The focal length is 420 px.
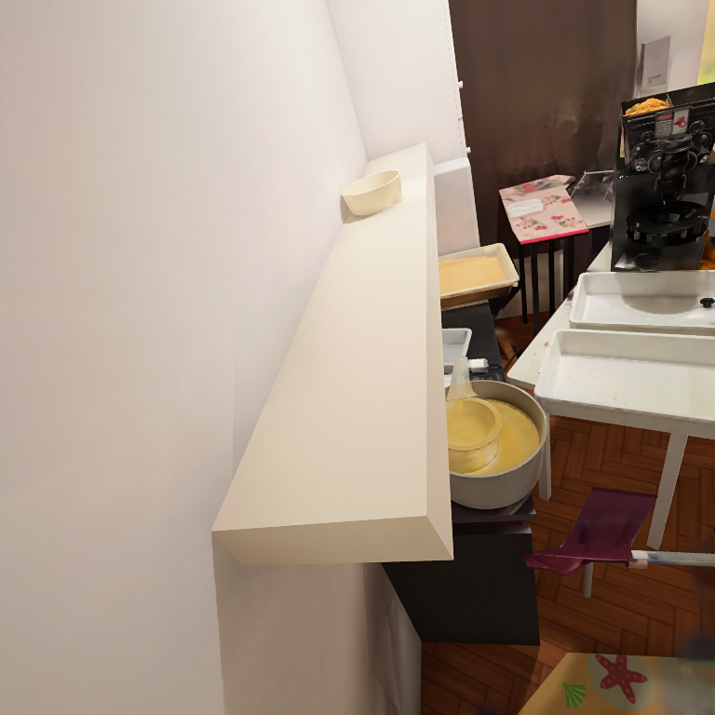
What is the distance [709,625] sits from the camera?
50.20 inches

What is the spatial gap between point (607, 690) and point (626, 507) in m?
0.619

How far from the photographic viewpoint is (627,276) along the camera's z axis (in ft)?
4.695

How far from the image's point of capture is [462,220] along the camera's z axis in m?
1.838

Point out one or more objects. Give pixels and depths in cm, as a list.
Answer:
- bowl (358, 200): 123.5 cm
- plastic kitchen utensil (473, 416): 106.8 cm
- black ring plate (687, 208): 125.9 cm
- white rectangular tray (476, 295): 165.9 cm
- maroon cloth (613, 530): 102.4 cm
- pink floral panel (560, 222): 187.6 cm

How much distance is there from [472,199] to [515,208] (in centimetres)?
38.6

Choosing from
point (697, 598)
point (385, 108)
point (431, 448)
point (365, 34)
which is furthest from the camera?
point (385, 108)

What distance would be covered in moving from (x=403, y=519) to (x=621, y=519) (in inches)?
34.31

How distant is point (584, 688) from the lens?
4.063 ft

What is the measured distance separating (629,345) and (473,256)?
0.829m

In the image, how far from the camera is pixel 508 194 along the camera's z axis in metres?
2.193

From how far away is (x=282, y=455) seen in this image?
1.875 feet

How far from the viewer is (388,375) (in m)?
0.631

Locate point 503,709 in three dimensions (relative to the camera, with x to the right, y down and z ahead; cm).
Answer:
(43.5, 105.3, 125.6)

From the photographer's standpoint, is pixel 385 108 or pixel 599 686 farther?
pixel 385 108

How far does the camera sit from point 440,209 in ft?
5.970

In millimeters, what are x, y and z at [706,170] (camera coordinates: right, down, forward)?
(1035, -554, 1248)

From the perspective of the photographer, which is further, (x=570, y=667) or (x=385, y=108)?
(x=385, y=108)
